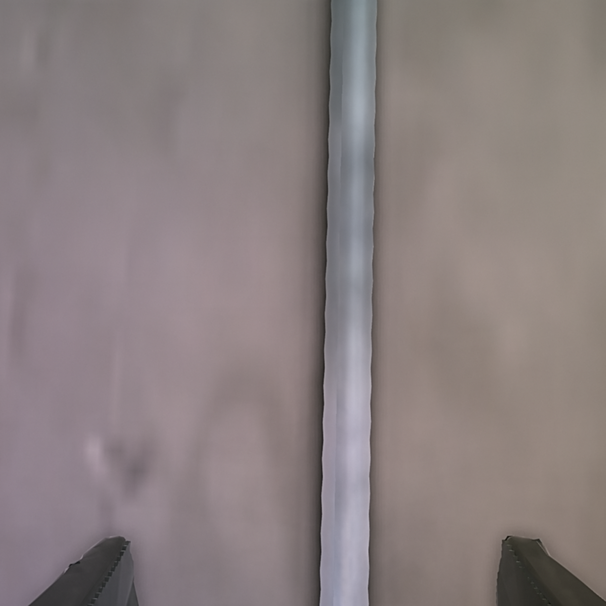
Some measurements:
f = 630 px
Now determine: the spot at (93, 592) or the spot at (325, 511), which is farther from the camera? The spot at (325, 511)
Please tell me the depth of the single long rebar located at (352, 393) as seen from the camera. 10.2cm
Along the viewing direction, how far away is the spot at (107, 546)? 8.6cm
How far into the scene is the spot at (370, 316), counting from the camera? 10.5cm
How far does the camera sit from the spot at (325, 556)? 10.2cm
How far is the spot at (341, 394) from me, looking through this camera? 10.2cm
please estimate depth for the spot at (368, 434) 10.3cm
